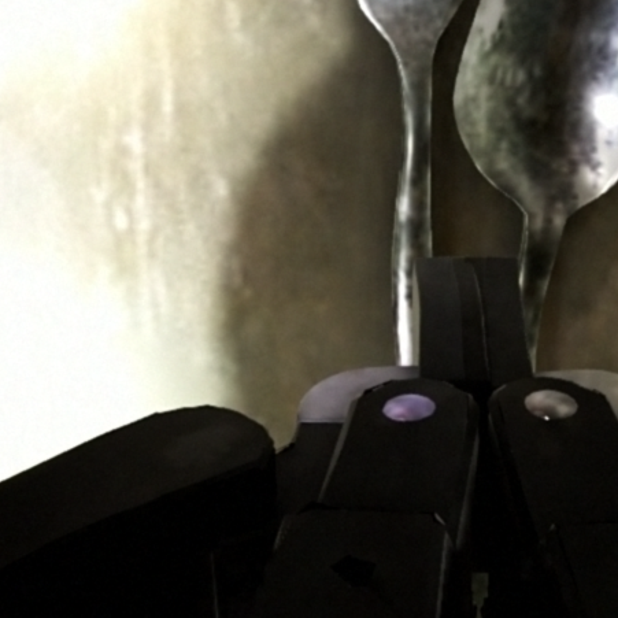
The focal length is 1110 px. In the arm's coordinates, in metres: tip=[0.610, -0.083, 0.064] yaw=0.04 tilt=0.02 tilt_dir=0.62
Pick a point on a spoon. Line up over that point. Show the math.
Spoon: pixel (580, 73)
Where the gripper would land: (449, 177)
Gap right in the picture ≈ 0.024 m
Gap up in the picture ≈ 0.020 m
Picture right, in the arm's axes = (cos(yaw), sin(yaw)) = (cos(0.04), sin(0.04)) = (0.999, 0.040)
Picture up, in the arm's axes = (-sin(yaw), cos(yaw)) = (-0.040, 0.999)
Move = gap right × picture right + gap up × picture up = 0.024 × (0.999, 0.040) + 0.020 × (-0.040, 0.999) = (0.023, 0.021) m
Goal = tip + move = (0.610, -0.083) + (0.023, 0.021) = (0.633, -0.062) m
Distance to move = √(0.023² + 0.021²) = 0.031 m
Lined up to begin with (within 0.02 m)? 0.031 ≥ 0.02, so no
